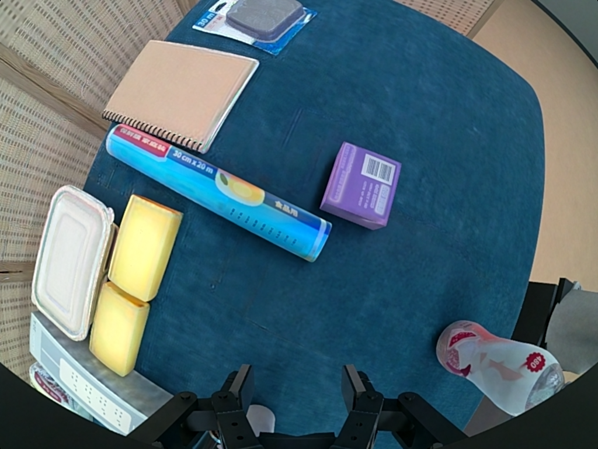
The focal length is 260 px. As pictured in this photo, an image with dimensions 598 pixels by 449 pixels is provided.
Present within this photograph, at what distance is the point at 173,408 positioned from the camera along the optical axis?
0.087 metres

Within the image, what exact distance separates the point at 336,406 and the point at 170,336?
230mm

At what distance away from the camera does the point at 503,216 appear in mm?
299

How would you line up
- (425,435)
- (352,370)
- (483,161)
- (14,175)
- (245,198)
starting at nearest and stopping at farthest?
(425,435)
(352,370)
(245,198)
(483,161)
(14,175)

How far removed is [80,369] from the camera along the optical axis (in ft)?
0.664

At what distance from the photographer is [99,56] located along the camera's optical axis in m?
0.431

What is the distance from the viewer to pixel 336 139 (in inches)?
11.86

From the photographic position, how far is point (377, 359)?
278 mm

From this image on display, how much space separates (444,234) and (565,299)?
32.2cm

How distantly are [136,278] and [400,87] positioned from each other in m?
0.420

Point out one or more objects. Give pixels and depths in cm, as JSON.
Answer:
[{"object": "long blue roll", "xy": [197, 182], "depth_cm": 24.7}, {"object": "tan spiral notebook", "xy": [191, 113], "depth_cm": 29.2}, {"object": "purple box", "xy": [345, 194], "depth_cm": 25.0}, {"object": "yellow sponge", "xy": [128, 269], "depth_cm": 24.6}]

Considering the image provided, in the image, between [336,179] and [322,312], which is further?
[322,312]

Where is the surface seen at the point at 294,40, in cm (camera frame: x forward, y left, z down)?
(31.5, 0.7, -27.5)

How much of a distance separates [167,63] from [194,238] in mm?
267

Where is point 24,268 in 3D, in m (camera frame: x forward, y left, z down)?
(0.435, 0.808, 0.130)

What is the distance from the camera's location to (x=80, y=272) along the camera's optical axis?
22.1cm

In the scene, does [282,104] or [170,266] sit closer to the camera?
[170,266]

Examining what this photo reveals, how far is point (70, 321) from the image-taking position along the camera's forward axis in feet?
0.700
